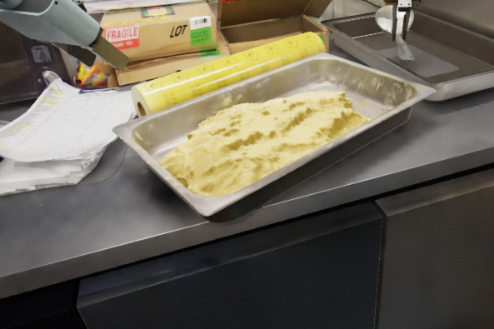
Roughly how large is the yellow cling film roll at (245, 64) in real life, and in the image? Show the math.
Real size ≈ 46.9 cm
Edge pixels: (133, 102), (321, 40)
Size in the image = √((321 - 133)² + (102 - 40)²) = 198 px
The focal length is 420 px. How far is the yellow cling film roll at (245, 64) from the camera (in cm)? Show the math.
Depth = focal length · real size / size in the image = 420 · 46.9 / 198 = 99.5 cm
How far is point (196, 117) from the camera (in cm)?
84.4
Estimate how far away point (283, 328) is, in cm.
78.2
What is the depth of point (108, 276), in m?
0.639
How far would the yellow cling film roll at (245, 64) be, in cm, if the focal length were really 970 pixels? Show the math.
Depth = focal length · real size / size in the image = 970 · 46.9 / 198 = 229.8 cm
